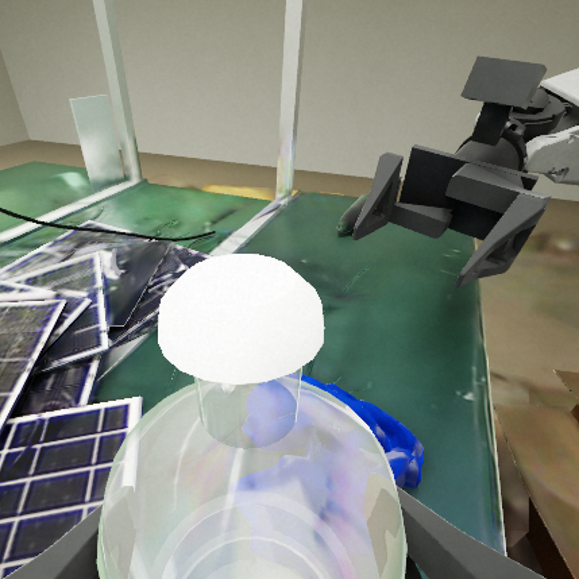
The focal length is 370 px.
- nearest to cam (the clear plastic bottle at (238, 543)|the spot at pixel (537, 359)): the clear plastic bottle at (238, 543)
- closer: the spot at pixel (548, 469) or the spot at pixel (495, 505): the spot at pixel (495, 505)
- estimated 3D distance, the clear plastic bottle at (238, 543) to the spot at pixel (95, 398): 377 mm
